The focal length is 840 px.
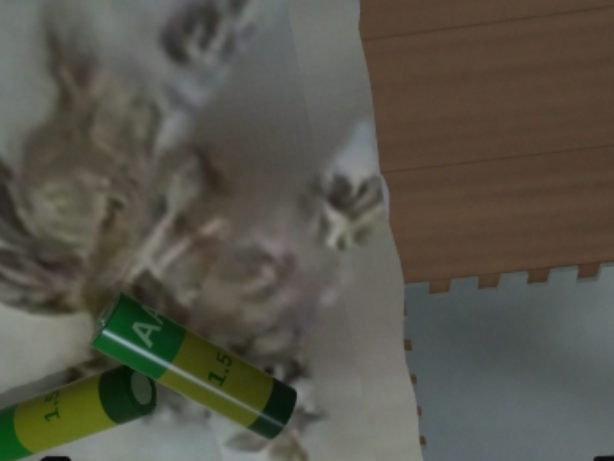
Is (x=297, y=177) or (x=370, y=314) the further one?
(x=370, y=314)

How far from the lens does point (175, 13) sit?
16.1cm

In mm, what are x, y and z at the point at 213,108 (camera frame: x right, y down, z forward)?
(-19, -25, 172)

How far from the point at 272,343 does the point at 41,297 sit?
5.6 centimetres

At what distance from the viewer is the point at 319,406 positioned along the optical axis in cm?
21.6

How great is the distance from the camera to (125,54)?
0.547 feet

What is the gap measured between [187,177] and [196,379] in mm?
48

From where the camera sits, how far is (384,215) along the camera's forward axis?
7.32 inches

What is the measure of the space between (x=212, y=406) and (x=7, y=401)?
6.0 cm

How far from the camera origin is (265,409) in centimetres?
20.0

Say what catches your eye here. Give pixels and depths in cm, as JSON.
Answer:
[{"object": "green-yellow battery", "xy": [207, 386], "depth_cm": 19.6}]

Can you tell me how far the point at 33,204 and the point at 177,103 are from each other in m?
0.042

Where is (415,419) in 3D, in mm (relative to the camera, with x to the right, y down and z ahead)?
(29, 50, 220)

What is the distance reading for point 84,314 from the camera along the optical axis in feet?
0.670

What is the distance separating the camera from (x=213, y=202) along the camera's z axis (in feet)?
0.605

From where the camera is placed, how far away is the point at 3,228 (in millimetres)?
192
